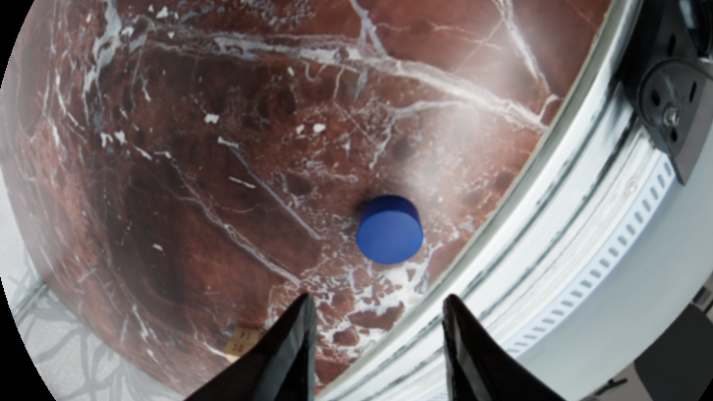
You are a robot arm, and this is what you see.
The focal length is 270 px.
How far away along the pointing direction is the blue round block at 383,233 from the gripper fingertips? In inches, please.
about 1.2 in
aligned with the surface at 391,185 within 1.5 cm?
no
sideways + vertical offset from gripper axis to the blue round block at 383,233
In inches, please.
right 0.1 in, then up 0.5 in
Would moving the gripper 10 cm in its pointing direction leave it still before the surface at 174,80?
no
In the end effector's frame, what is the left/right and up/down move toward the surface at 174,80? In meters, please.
left 0.104 m, then up 0.087 m
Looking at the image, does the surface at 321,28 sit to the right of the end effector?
no
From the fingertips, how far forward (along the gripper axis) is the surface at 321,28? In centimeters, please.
about 5.0 cm
